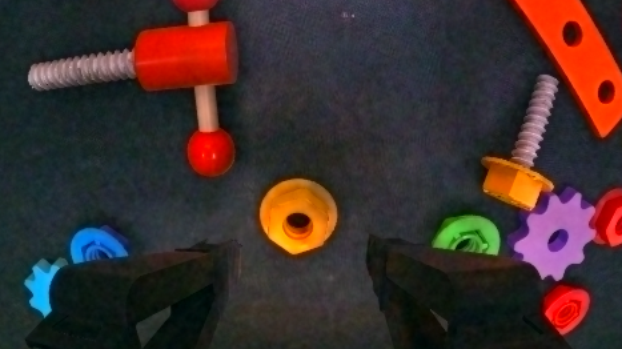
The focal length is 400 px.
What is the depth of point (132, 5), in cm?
14.9
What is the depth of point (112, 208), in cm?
17.3
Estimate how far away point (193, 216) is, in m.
0.174
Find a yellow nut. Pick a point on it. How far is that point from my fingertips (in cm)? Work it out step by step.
Where the fingertips would meet: pixel (304, 246), depth: about 14.6 cm
Yellow nut: pixel (292, 193), depth: about 16.6 cm
Ahead = object depth - fingertip depth = 16.6 - 14.6 = 2.0 cm
Right of the fingertips: about -0.6 cm
Down from the fingertips: about -1.8 cm
Total distance = sqrt(ahead^2 + right^2 + down^2) = sqrt(2.0^2 + (-0.6)^2 + (-1.8)^2) = 2.8 cm
